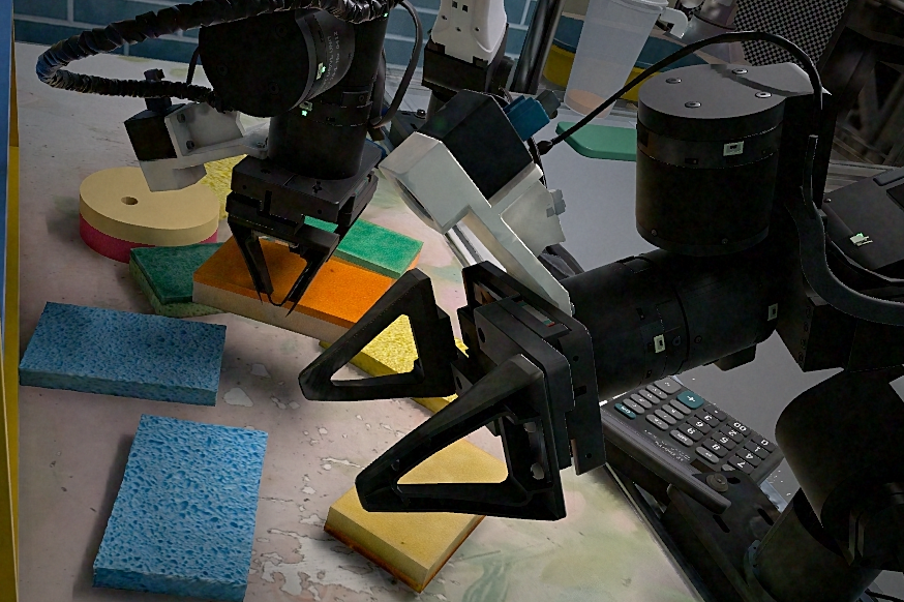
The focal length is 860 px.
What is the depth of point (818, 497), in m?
0.45
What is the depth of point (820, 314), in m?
0.36
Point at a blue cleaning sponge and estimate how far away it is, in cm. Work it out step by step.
Pixel: (150, 536)
Edge pixels: (116, 500), (255, 519)
Size in the image = √((255 - 116)² + (519 - 500)²) = 140 px
Real size ≈ 7.4 cm
Distance from the camera = focal length × real size / size in the image = 860 × 7.4 / 140 = 45.5 cm
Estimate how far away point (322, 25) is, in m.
0.40
